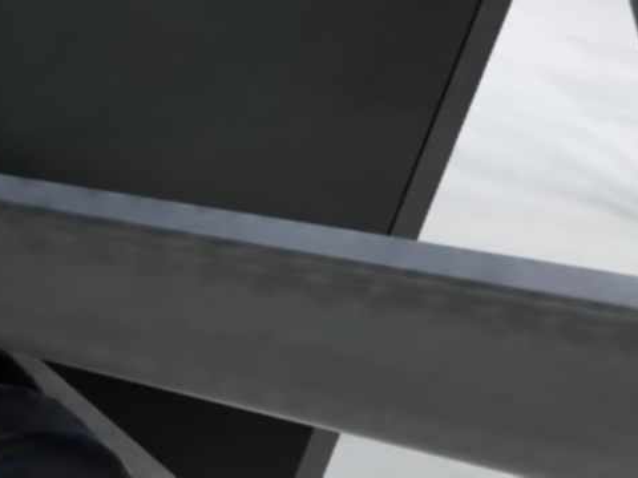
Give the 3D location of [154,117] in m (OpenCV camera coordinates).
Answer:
(-0.031, -0.023, 0.467)

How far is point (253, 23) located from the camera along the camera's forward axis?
18.57 inches

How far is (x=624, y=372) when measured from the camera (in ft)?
1.233

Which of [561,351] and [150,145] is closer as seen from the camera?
[561,351]

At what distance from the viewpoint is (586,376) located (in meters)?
0.377

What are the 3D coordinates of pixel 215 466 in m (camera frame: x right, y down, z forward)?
(-0.023, 0.052, 0.557)

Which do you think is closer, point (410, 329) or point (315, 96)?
point (410, 329)

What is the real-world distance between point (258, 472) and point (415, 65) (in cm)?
10.3

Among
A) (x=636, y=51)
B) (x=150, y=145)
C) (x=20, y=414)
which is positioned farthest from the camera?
(x=636, y=51)

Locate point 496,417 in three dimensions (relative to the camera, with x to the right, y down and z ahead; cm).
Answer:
(2.8, 2.8, 38.3)

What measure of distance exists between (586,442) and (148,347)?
72mm

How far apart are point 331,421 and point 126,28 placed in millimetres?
99

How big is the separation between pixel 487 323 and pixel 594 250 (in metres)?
0.527

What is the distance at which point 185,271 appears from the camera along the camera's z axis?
392 mm

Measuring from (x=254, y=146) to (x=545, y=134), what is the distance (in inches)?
22.95

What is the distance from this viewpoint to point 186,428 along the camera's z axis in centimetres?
56.5

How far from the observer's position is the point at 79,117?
455 mm

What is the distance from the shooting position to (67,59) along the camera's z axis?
17.59 inches

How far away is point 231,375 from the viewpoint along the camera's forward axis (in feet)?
1.290

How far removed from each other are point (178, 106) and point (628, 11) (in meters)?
1.026

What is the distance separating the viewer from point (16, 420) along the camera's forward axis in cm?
40.8

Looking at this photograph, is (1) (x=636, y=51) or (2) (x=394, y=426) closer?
(2) (x=394, y=426)

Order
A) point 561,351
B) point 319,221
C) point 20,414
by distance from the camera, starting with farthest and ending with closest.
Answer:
point 319,221, point 20,414, point 561,351
